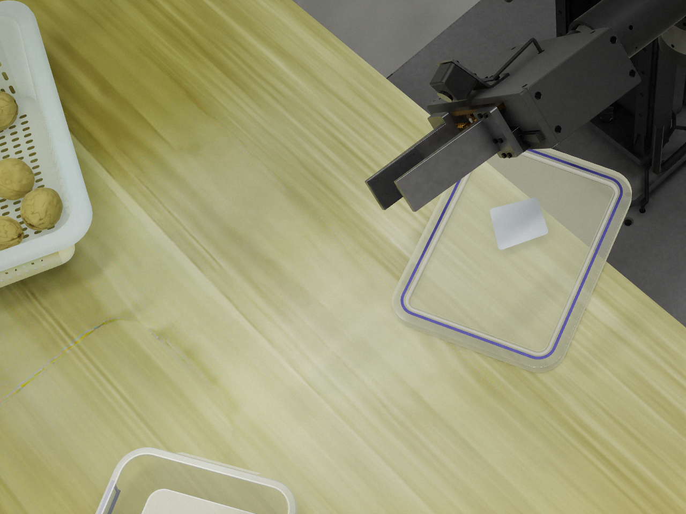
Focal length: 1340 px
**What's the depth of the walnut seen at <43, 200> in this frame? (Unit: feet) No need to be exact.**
4 feet.

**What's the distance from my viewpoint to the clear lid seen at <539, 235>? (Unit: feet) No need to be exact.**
4 feet.

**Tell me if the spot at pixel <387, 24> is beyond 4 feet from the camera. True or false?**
True.

